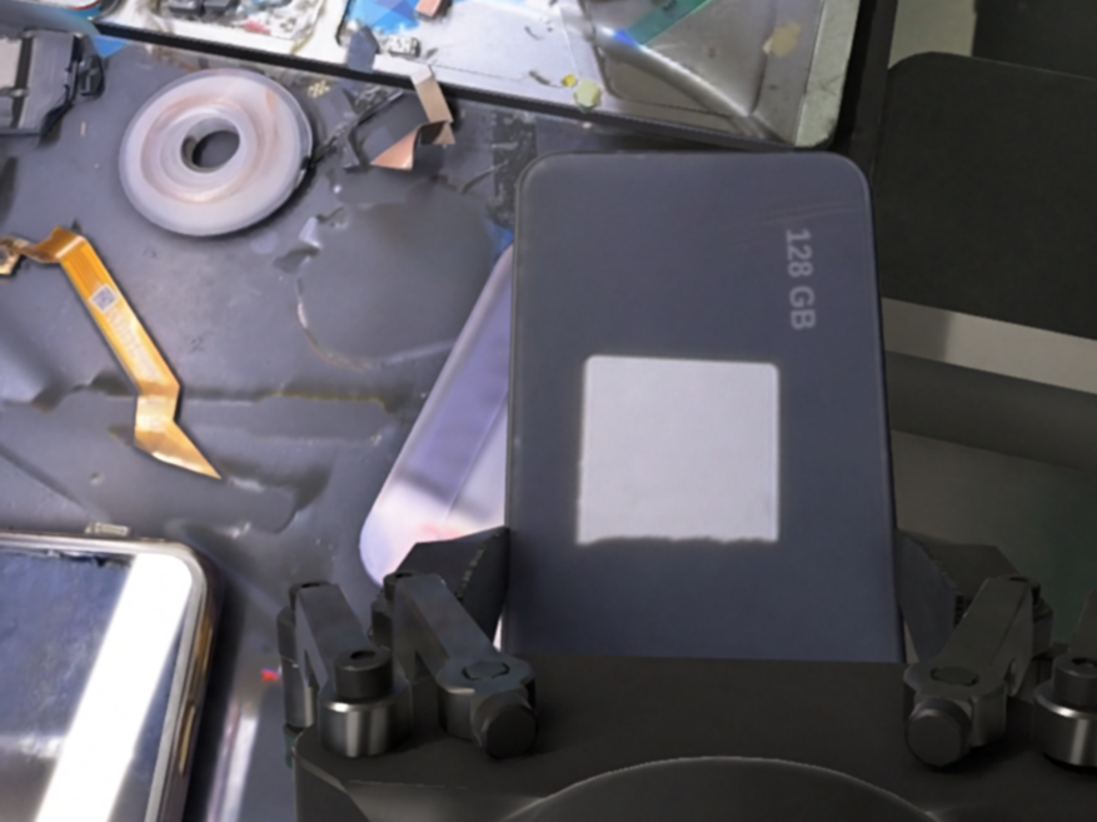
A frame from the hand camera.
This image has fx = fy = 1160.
1. How wide must the gripper open to fit around the whitish spool @ (x=207, y=203)?
2.1 inches.
2. Can you measure the whitish spool @ (x=207, y=203) to the orange flex cable @ (x=85, y=280)?
1.5 inches.
